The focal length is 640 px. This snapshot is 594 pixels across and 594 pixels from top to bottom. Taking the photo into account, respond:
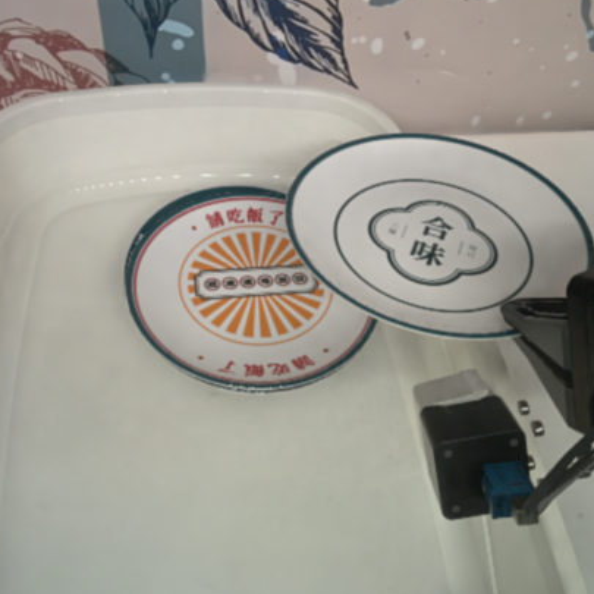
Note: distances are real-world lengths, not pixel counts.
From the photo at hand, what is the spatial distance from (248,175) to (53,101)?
170 millimetres

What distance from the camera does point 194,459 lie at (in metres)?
0.410

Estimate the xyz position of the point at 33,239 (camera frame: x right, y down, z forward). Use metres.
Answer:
(-0.208, -0.046, 0.500)

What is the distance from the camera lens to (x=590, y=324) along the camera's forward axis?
24.6 centimetres

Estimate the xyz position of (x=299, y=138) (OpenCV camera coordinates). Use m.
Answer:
(0.002, -0.136, 0.538)

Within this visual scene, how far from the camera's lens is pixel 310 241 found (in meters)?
0.361

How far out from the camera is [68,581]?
36.3 cm

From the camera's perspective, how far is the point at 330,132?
1.741ft

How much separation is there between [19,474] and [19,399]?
51mm

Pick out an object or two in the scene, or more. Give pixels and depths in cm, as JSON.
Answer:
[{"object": "white plate", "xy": [462, 200], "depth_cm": 40.7}]

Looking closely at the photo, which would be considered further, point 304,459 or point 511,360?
point 511,360

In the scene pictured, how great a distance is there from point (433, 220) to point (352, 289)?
0.087 metres

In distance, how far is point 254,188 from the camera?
513 millimetres

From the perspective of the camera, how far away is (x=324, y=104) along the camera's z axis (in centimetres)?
51.4

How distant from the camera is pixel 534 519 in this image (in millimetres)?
198

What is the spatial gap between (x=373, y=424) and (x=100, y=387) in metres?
0.185

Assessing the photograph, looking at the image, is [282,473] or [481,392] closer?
[481,392]

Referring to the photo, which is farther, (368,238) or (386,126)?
(386,126)
